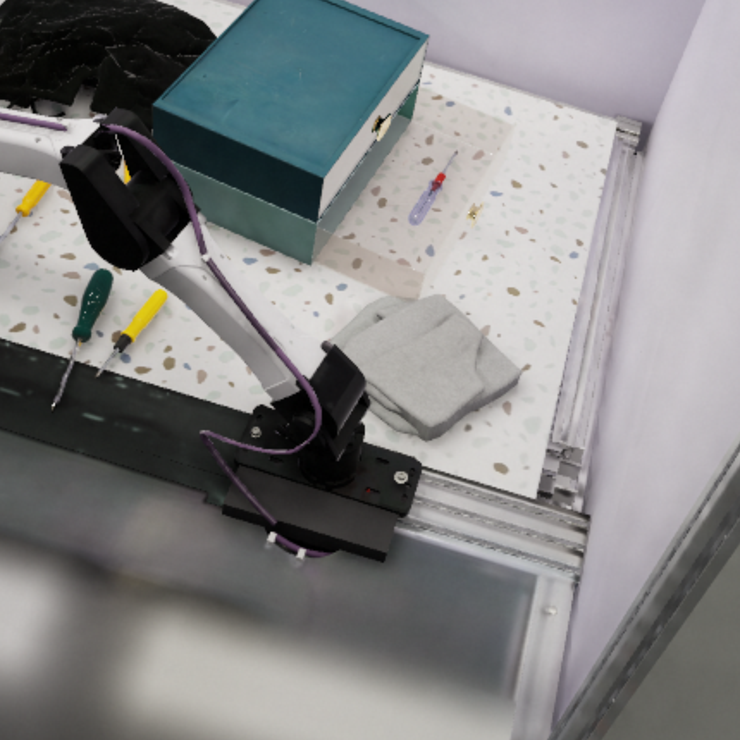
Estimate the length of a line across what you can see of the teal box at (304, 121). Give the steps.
Real size ≈ 40.8 cm
Opposite edges: (185, 70), (482, 199)
Size in the image = √((482 - 185)² + (199 - 70)²) = 324 px
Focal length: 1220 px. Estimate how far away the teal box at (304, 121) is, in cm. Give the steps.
Distance from the camera = focal length · real size / size in the image = 1220 · 40.8 / 324 = 153.6 cm
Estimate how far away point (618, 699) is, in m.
0.967
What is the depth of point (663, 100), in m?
1.866
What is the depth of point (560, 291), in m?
1.614
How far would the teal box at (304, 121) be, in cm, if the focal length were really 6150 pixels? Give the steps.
Distance from the camera = focal length · real size / size in the image = 6150 · 40.8 / 324 = 774.4 cm
